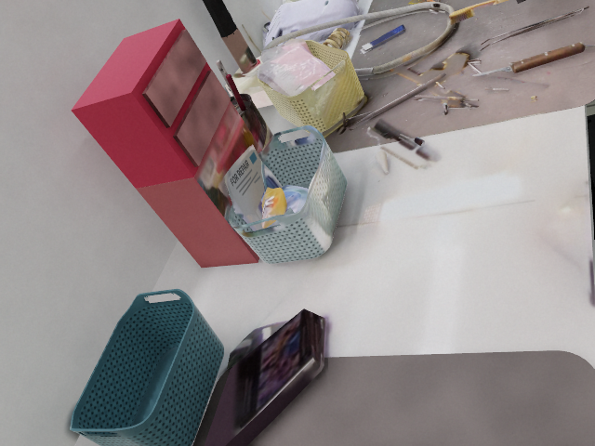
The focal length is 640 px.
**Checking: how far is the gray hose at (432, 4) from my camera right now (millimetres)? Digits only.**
1057

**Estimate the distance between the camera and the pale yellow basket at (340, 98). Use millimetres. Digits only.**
927

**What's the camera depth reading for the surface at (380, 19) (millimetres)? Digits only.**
1134

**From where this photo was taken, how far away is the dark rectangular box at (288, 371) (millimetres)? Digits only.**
628

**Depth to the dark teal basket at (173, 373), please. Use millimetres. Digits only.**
627

